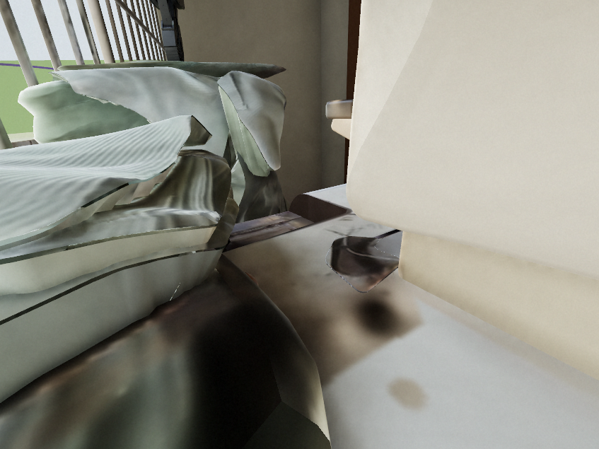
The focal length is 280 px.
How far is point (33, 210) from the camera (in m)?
0.044
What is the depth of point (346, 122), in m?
0.106
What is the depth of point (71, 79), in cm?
24.5
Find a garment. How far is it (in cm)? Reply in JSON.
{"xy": [248, 116], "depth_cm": 29.5}
